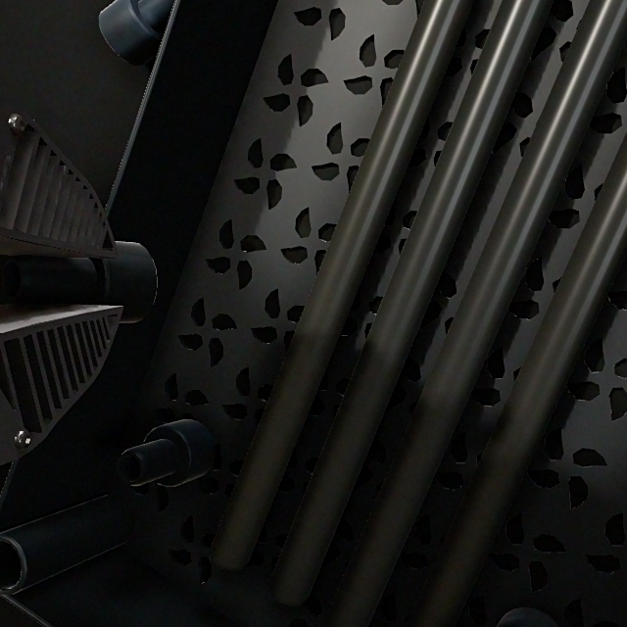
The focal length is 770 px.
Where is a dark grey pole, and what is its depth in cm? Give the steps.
Pixel: (358, 602)
Edges: (459, 302), (502, 321)
Apparent span = √((502 − 459)² + (321 − 302)²) = 47 px
Real span ≈ 1.3 cm
Distance = focal length × real span ÷ apparent span = 770 × 1.3 ÷ 47 = 21.3 cm
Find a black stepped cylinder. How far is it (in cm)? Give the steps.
Pixel: (163, 450)
Edges: (118, 475), (212, 438)
Apparent span = √((212 − 118)² + (475 − 438)²) = 101 px
Real span ≈ 3.2 cm
Distance = focal length × real span ÷ apparent span = 770 × 3.2 ÷ 101 = 24.4 cm
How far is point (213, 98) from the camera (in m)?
0.238
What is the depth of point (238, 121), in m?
0.254
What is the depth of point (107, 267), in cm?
18.0
